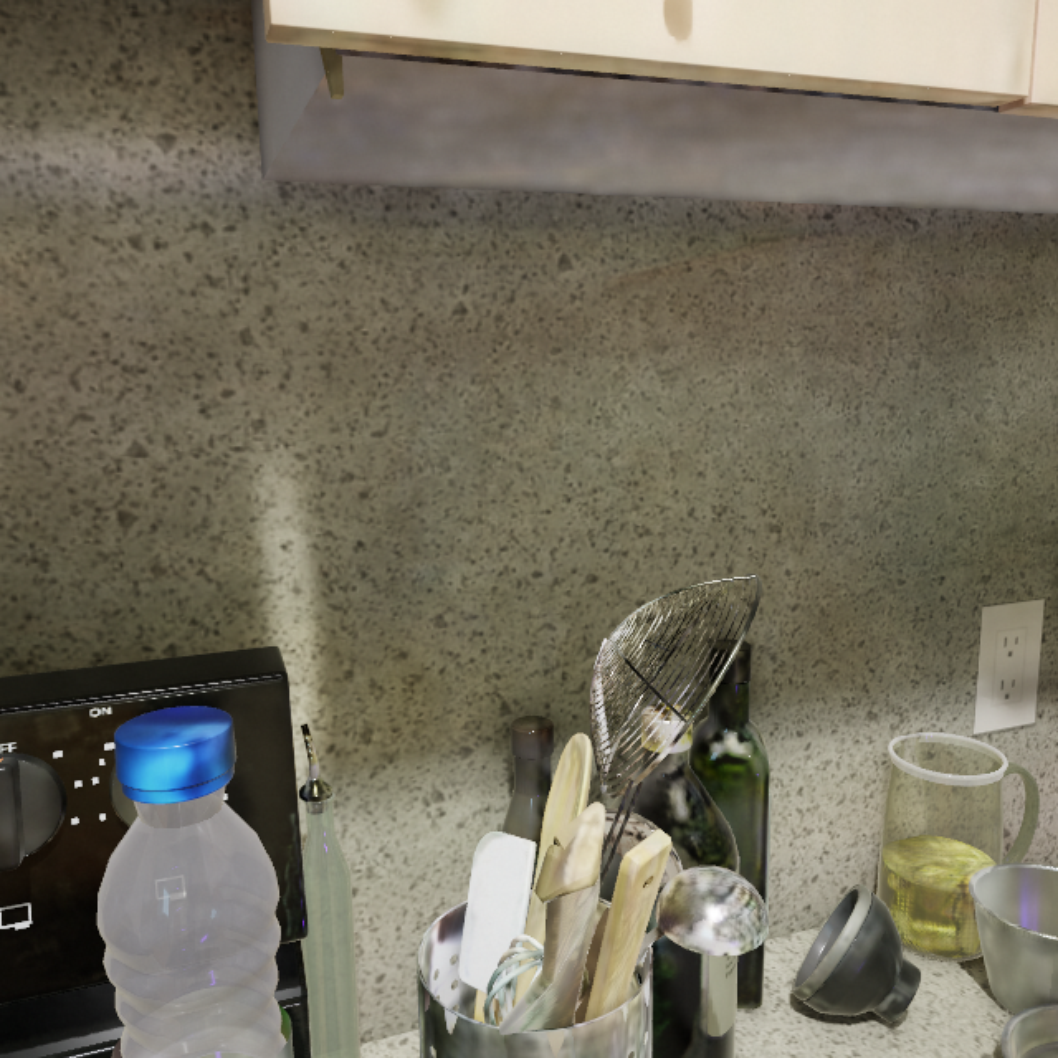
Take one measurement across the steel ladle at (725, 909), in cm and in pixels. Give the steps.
Actual size: about 5.6 cm
Edge pixels: (656, 918), (765, 904)
Size in pixels = sqrt((765 - 656)^2 + (918 - 904)^2) = 110 px
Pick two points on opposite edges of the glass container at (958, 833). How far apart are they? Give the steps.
Actual size: about 17.6 cm
Edge pixels: (948, 960), (967, 737)
Size in pixels = sqrt((967 - 948)^2 + (960 - 737)^2) = 224 px
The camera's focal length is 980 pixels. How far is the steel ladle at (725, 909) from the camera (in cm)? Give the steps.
Distance from the camera = focal length * actual size / size in pixels = 980 * 5.6 / 110 = 49.9 cm
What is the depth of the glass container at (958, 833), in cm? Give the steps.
Distance from the camera = focal length * actual size / size in pixels = 980 * 17.6 / 224 = 77.0 cm
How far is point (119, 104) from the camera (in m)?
0.551
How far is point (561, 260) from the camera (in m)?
0.656
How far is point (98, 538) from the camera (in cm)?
58.4
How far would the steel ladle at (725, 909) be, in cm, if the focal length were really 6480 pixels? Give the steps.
Distance from the camera = focal length * actual size / size in pixels = 6480 * 5.6 / 110 = 329.9 cm
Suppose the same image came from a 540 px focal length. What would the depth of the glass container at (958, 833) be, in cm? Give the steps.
Distance from the camera = focal length * actual size / size in pixels = 540 * 17.6 / 224 = 42.4 cm
